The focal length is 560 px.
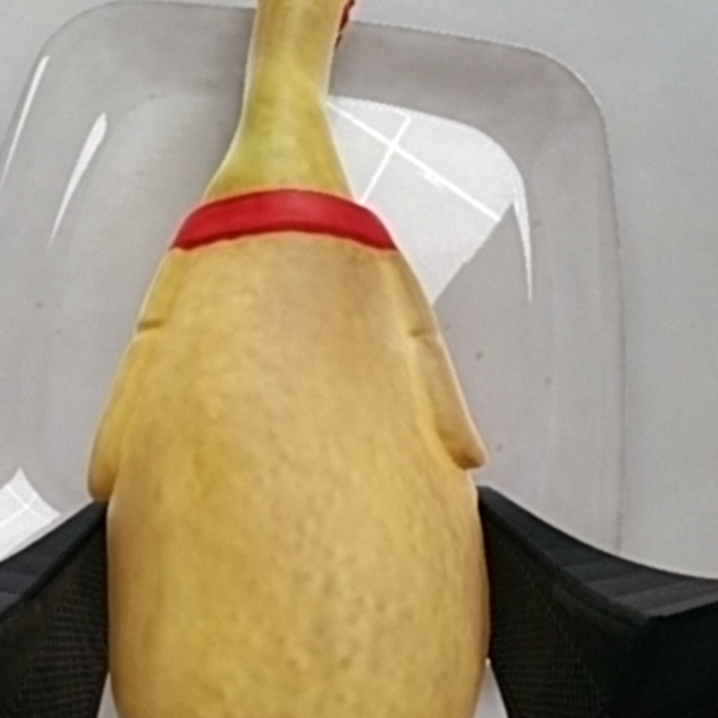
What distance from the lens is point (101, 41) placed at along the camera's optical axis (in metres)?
0.178

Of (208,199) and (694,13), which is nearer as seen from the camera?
(208,199)

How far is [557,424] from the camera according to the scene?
0.182 m

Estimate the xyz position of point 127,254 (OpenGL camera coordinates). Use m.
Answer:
(-0.080, 0.036, -0.179)

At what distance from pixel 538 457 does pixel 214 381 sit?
0.130 metres

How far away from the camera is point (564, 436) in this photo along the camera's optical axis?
0.180m

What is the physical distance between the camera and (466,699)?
83mm

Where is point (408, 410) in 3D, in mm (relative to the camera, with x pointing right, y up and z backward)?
(9, -9, -101)

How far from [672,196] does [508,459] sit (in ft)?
0.495

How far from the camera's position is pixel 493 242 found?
0.198 metres

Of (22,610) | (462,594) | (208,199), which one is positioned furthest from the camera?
(208,199)

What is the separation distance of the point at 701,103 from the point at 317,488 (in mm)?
299

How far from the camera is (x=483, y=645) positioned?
3.73 inches

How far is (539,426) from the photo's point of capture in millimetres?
184

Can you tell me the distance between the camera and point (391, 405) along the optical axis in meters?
0.098

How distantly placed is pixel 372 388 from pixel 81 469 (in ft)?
0.382

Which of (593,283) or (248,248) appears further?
(593,283)
